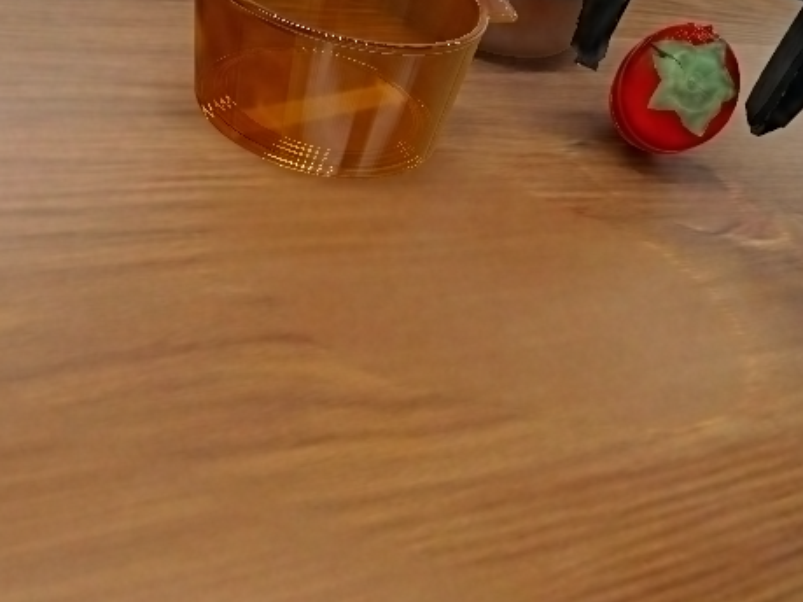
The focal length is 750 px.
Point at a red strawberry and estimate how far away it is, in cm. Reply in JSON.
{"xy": [672, 72], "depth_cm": 23.8}
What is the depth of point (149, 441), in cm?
14.3
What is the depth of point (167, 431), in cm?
14.5
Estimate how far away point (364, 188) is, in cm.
21.6
